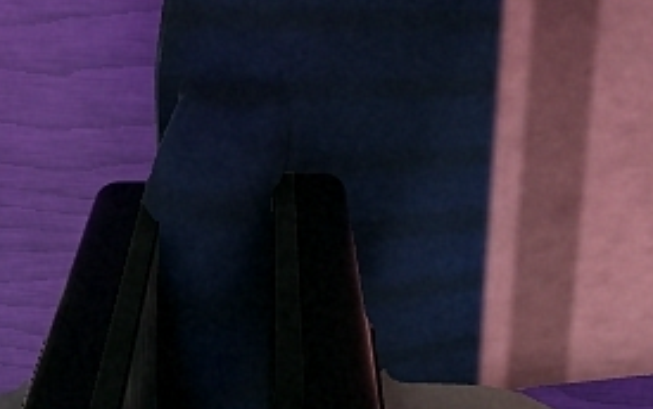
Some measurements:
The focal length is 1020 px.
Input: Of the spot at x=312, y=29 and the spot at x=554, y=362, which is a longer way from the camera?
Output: the spot at x=554, y=362
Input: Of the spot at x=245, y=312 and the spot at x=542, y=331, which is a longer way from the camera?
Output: the spot at x=542, y=331
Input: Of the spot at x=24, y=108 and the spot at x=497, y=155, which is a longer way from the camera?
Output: the spot at x=24, y=108
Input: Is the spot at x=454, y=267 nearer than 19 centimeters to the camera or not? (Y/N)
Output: Y
